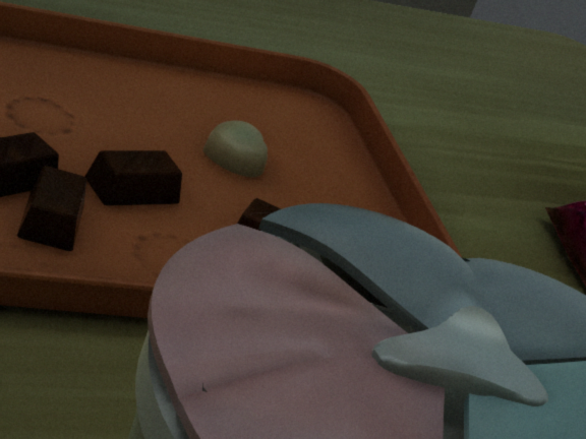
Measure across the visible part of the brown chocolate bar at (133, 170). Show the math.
Real size ≈ 2.5 cm
Edges: (133, 150), (133, 205)
Apparent size = 205 − 150 = 55 px
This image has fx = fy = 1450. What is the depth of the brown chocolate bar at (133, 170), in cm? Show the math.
Distance = focal length × real size / apparent size = 1450 × 2.5 / 55 = 65.9 cm
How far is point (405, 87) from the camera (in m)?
0.83
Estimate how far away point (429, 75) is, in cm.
85.4
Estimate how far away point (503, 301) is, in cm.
34.9
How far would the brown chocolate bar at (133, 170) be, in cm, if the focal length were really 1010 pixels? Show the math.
Distance = focal length × real size / apparent size = 1010 × 2.5 / 55 = 45.9 cm
